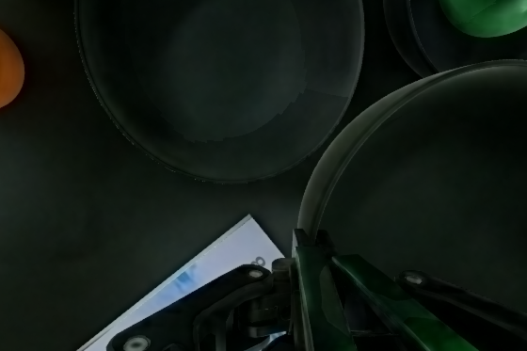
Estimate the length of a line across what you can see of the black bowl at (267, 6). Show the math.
True size ≈ 16.6 cm
Edge pixels: (74, 19), (364, 19)
Size in the image = 364 - 74 = 290 px
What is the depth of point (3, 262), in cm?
28.0
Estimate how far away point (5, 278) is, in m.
0.28
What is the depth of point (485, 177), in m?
0.23
